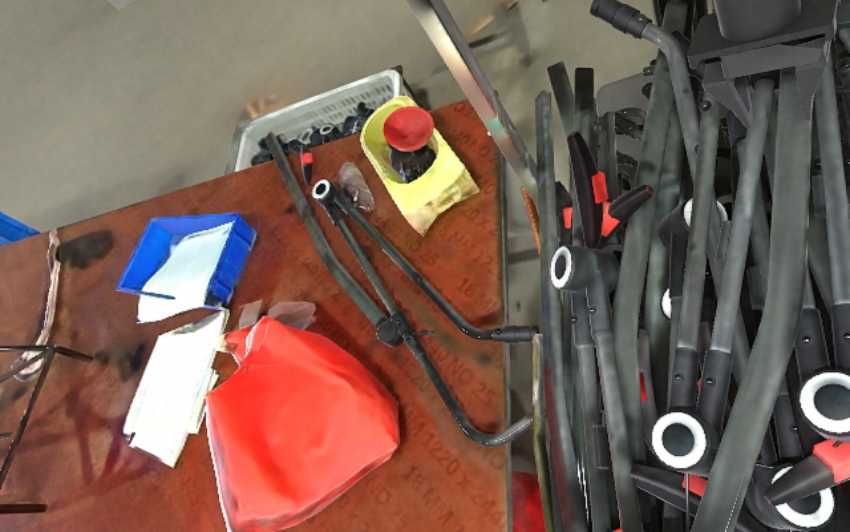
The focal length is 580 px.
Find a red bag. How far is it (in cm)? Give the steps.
Pixel: (308, 389)
Endpoints: (208, 435), (396, 400)
Size in the image = √((396 − 208)² + (435 − 400)²) = 191 px
Real size ≈ 35.7 cm
Depth = focal length × real size ÷ size in the image = 580 × 35.7 ÷ 191 = 108.4 cm
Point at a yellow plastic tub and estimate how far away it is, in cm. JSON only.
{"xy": [421, 193], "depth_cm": 109.2}
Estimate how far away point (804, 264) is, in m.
0.50
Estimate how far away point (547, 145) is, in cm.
82.6
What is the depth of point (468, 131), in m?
1.23
